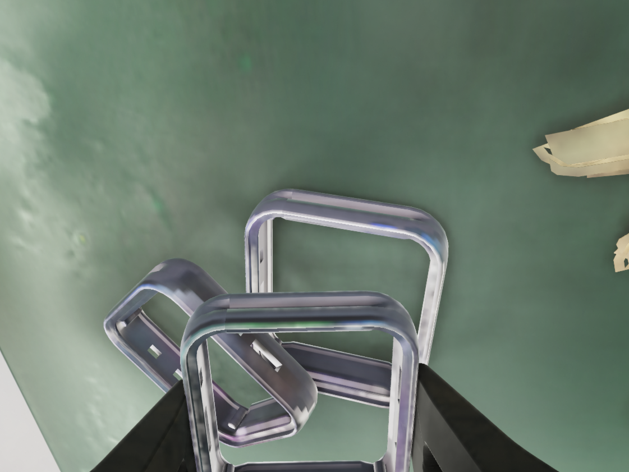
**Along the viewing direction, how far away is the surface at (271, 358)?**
127mm.

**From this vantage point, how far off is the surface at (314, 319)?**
95mm.

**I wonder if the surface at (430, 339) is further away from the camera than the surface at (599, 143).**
Yes.

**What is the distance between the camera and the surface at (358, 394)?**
135mm.

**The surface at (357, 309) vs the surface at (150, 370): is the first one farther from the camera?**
No.

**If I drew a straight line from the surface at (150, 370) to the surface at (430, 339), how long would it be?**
75mm.

